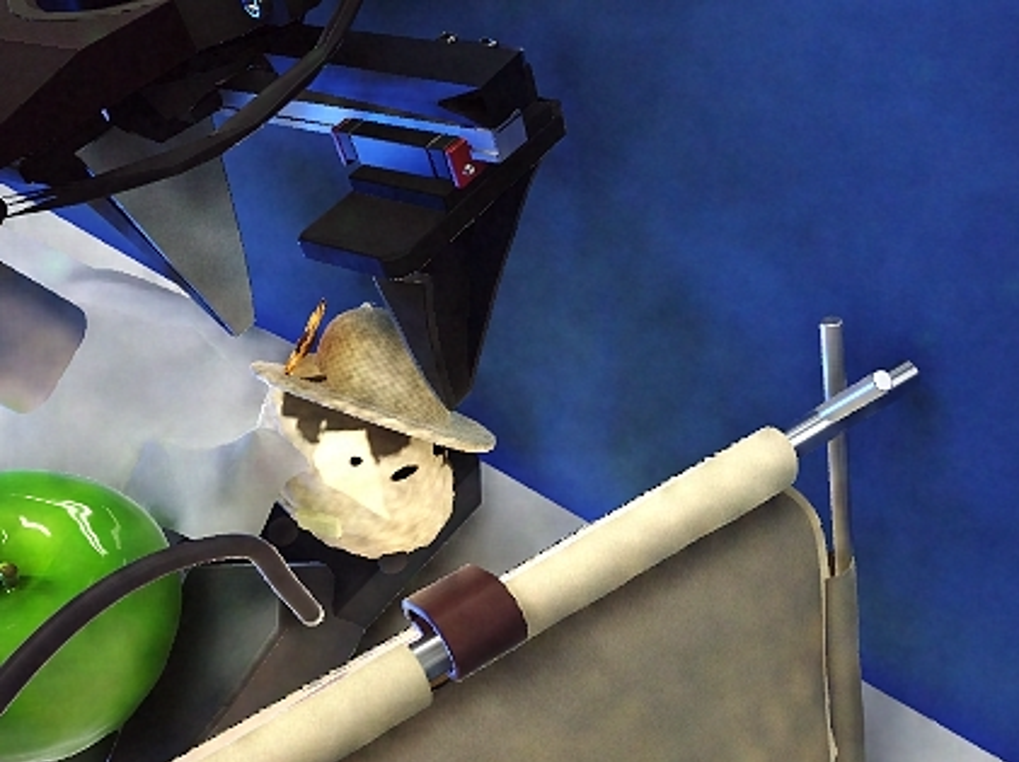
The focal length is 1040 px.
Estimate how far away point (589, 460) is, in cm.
35.8
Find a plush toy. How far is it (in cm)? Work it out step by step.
Position in the image: (371, 439)
Opposite edges: (271, 363), (433, 539)
Apparent size = √((433 − 271)² + (539 − 363)²) = 239 px
Real size ≈ 7.0 cm
Depth = focal length × real size / apparent size = 1040 × 7.0 / 239 = 30.5 cm
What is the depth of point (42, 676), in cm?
25.9
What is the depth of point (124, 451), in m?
0.33
